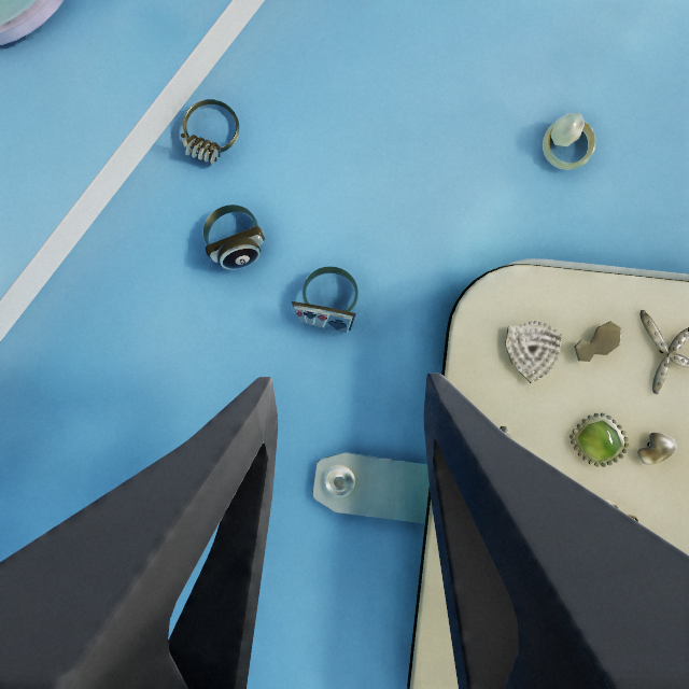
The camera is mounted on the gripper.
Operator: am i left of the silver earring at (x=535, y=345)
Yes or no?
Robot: Yes.
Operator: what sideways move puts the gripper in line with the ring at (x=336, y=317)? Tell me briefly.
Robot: That's 0.005 m to the left.
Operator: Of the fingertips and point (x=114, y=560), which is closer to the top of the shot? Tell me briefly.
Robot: The fingertips are nearer the top of the shot than point (x=114, y=560).
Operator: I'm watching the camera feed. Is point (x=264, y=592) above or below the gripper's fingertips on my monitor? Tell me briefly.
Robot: In the image, point (x=264, y=592) is below the gripper's fingertips.
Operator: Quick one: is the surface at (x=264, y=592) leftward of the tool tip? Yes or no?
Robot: Yes.
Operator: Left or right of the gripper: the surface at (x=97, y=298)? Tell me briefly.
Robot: Left, judging by the image.
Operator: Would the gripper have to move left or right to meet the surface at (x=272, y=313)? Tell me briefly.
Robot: For the surface at (x=272, y=313), it's left.
